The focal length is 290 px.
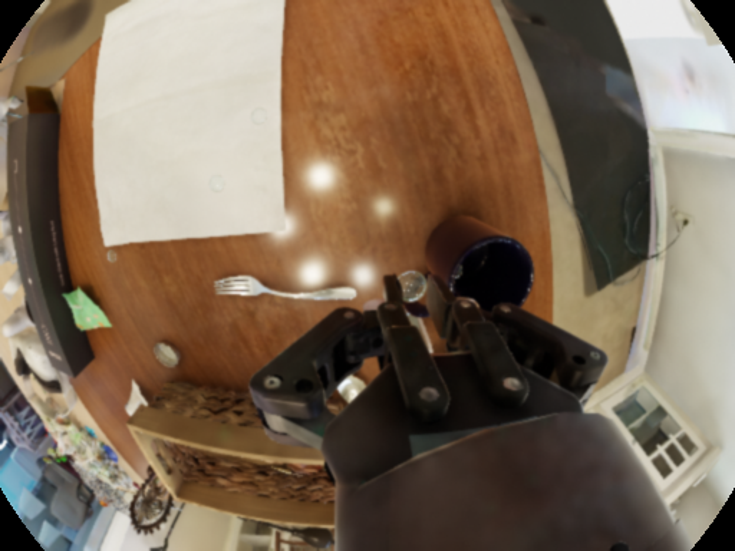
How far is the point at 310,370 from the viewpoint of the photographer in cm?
8.8

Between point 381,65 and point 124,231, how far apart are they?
1.214ft

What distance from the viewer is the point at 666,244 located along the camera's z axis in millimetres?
1085

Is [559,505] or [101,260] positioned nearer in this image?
[559,505]

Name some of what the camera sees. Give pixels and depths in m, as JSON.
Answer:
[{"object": "green wrapper", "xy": [88, 310], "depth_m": 0.310}, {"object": "silver fork", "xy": [250, 286], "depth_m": 0.323}, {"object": "white paper sheet", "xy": [168, 108], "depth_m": 0.239}, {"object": "long black box", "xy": [50, 316], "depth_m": 0.260}]

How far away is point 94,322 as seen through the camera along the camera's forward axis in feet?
1.07

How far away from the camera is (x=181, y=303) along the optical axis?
33.1 centimetres

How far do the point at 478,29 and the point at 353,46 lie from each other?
142 millimetres

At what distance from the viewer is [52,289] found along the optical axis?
0.26 metres

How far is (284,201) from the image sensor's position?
0.29m

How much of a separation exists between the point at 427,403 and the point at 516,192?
302 millimetres

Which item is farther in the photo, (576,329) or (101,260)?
(576,329)

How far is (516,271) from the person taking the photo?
255 millimetres

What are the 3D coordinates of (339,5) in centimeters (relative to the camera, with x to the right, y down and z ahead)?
(-2.9, -28.4, 21.3)

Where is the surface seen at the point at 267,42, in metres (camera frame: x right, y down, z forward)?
(-0.104, -0.242, 0.223)

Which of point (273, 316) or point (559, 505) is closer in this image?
point (559, 505)

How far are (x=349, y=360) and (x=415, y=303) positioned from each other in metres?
0.16

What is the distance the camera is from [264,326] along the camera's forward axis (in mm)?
346
